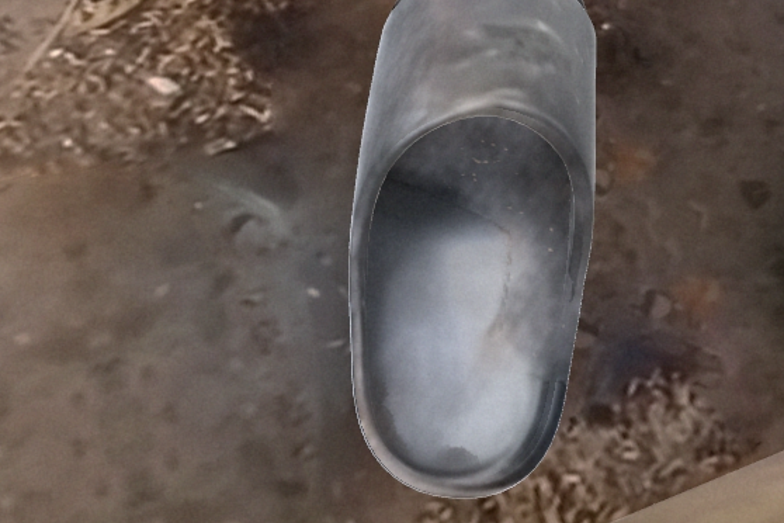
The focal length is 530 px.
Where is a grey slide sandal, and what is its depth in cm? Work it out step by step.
Pixel: (462, 354)
Edges: (352, 212), (592, 236)
Size in the image = √((592 − 352)² + (236 − 212)²) = 241 px
Actual size ≈ 10.2 cm
Distance from the camera = focal length × actual size / size in the image = 530 × 10.2 / 241 = 22.4 cm
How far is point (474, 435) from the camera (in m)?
0.228
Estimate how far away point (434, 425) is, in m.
0.228
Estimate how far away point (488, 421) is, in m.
0.229
